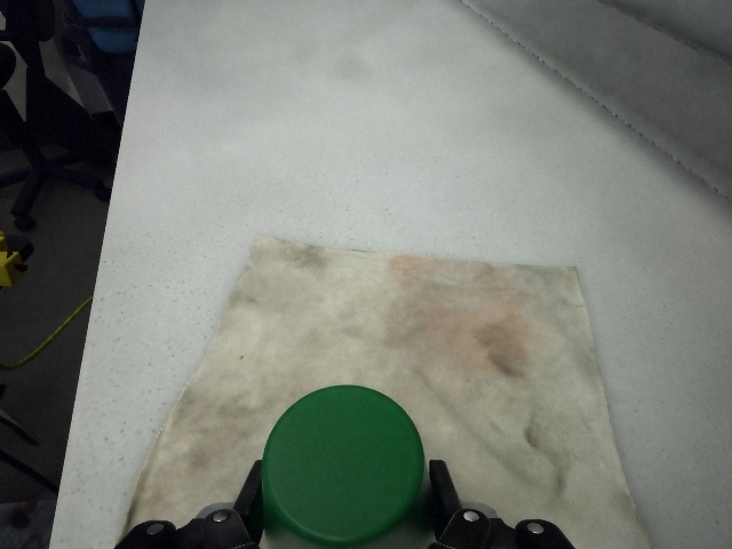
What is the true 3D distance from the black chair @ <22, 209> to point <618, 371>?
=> 202.5cm
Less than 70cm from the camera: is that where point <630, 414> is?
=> yes
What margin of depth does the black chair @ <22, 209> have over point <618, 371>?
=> 137.6cm
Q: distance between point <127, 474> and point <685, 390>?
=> 37.1cm
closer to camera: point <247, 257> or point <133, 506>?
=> point <133, 506>
